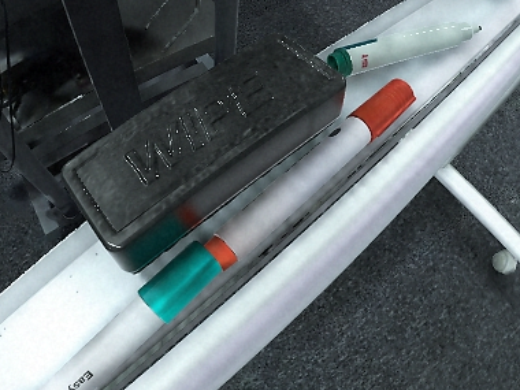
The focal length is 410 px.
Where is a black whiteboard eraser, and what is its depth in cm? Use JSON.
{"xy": [184, 162], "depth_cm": 15.8}
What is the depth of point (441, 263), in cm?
102.3
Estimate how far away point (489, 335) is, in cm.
95.4
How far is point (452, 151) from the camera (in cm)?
19.9
